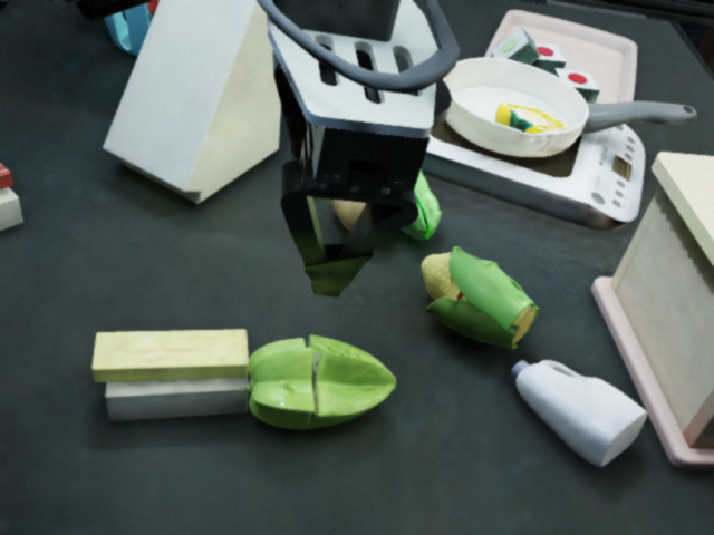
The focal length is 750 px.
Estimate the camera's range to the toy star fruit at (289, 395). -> Around 36.7 centimeters
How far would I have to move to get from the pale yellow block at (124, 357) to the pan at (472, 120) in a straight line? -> Around 30.6 centimeters
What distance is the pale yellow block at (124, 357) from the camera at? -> Around 37.1 centimeters
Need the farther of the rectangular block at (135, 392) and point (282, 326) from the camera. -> Point (282, 326)
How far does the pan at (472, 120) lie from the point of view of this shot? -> Around 54.5 centimeters
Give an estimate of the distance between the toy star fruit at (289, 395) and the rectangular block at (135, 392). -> Around 7.7 centimeters
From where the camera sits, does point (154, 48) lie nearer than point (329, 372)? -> No
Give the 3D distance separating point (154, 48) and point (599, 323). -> Around 35.0 centimeters
